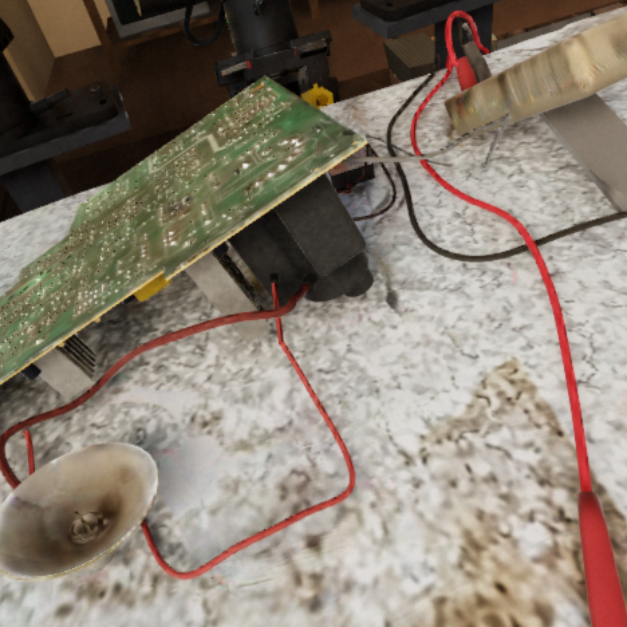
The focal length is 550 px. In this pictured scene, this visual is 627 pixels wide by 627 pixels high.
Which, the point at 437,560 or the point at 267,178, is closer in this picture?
the point at 437,560

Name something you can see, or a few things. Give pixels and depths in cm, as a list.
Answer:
- grey-brown round cup (71, 537): 20.0 cm
- green circuit board (286, 204): 22.4 cm

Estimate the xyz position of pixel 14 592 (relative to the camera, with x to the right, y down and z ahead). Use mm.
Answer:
(-112, 104, 208)

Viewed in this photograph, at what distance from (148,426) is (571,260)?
21.4cm

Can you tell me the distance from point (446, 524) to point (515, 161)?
0.737ft

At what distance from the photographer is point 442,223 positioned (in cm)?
30.6

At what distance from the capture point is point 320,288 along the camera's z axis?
10.36 inches

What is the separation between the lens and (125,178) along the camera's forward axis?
1.167 feet

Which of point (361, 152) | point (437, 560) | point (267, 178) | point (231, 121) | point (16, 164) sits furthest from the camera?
point (16, 164)

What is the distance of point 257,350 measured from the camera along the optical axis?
0.267 m

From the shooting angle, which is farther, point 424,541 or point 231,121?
point 231,121

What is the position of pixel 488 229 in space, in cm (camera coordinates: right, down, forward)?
(9.3, -4.5, 29.7)

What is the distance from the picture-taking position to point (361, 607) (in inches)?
7.33

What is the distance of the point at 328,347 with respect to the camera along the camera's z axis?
0.261 meters

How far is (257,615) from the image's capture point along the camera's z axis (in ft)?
0.622

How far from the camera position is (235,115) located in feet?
1.069

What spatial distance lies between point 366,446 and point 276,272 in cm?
8.5

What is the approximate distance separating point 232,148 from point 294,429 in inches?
5.82
